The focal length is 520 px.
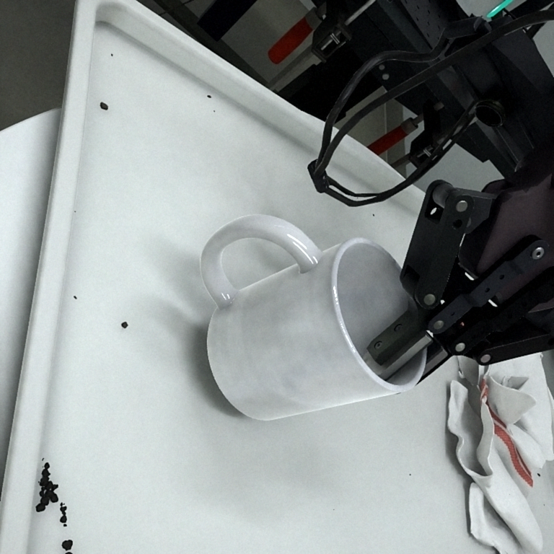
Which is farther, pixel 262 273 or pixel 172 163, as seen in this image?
pixel 262 273

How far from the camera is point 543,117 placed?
0.296 metres

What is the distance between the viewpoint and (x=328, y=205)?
491 mm

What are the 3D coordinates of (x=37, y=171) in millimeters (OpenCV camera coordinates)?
(-136, -60, 293)

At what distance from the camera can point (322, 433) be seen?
0.377m

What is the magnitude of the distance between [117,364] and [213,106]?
23.4 centimetres

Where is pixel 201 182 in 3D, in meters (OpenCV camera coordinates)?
(-0.055, -0.069, 0.378)

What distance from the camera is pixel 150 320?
12.05 inches

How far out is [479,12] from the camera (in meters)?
0.691

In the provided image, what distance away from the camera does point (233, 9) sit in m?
1.519

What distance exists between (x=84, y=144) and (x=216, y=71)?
0.140 meters

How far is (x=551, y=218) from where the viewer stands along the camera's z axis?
25.2cm

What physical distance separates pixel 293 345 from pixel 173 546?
124 millimetres

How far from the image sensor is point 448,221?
240 millimetres

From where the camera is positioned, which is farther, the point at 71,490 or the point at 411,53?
the point at 411,53

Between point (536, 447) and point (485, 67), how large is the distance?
0.411m

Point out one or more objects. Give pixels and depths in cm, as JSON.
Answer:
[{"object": "white towel", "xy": [502, 441], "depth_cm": 53.6}, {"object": "white mug", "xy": [270, 343], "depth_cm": 26.1}]

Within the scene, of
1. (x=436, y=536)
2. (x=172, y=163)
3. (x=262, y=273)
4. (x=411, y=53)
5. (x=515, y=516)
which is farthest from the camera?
(x=515, y=516)
